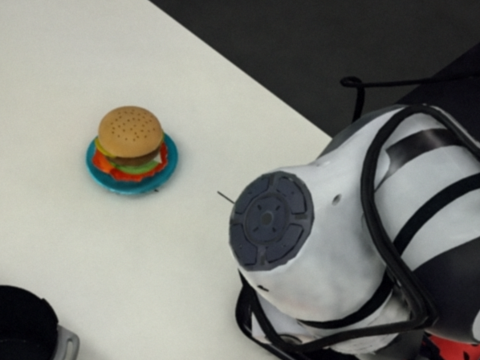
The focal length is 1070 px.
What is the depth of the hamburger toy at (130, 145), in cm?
112.8
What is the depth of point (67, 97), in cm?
120.3
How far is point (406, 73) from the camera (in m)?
2.376
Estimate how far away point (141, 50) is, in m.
1.259
